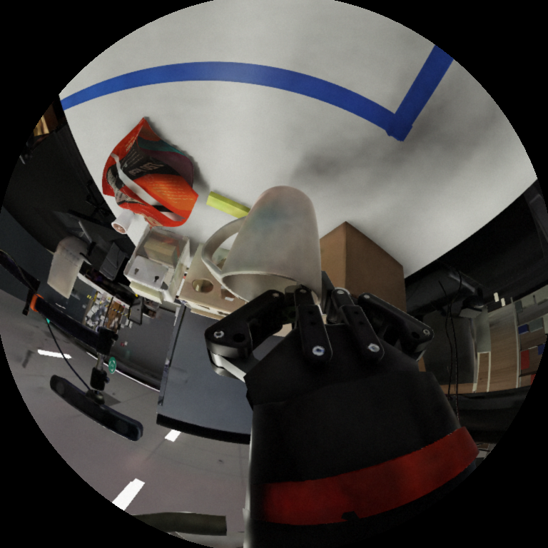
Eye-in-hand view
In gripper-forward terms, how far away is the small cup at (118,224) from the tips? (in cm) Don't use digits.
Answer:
Eighteen centimetres
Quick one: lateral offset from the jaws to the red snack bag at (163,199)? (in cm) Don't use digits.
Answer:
Left by nineteen centimetres
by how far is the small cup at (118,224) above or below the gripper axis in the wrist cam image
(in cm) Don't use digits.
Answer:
Up by four centimetres
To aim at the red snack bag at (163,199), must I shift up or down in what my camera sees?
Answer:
Up
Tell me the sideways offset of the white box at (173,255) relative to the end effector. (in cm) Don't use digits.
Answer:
Left by twenty-seven centimetres
